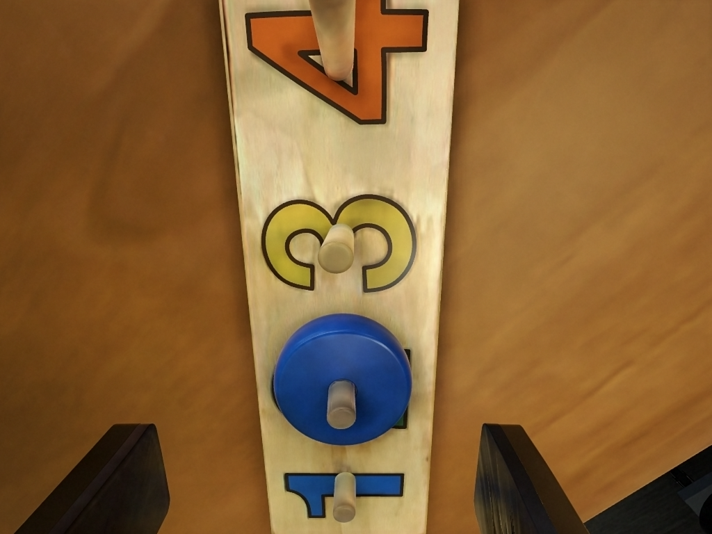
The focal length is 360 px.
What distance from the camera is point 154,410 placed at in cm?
12.6

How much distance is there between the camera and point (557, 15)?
0.304 ft

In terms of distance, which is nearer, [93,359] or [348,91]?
[348,91]

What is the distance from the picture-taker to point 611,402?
125 millimetres

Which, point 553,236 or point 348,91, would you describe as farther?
point 553,236

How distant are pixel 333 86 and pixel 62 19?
73mm

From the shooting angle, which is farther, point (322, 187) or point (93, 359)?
point (93, 359)

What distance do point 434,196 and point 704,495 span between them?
1.426 metres

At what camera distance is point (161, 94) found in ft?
0.321

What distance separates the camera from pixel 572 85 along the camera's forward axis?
0.097 metres

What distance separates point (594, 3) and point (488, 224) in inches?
2.38

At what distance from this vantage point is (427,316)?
0.338 feet

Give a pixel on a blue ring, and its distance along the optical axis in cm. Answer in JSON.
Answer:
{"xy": [303, 371], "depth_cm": 9.6}

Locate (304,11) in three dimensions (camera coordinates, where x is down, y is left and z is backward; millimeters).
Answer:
(-58, 12, -82)

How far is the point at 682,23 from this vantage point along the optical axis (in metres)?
0.093

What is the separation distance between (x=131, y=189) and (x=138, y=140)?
1.4 centimetres

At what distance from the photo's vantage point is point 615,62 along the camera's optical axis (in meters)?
0.096

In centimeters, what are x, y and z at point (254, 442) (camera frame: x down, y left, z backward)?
(6.3, 3.7, -13.0)
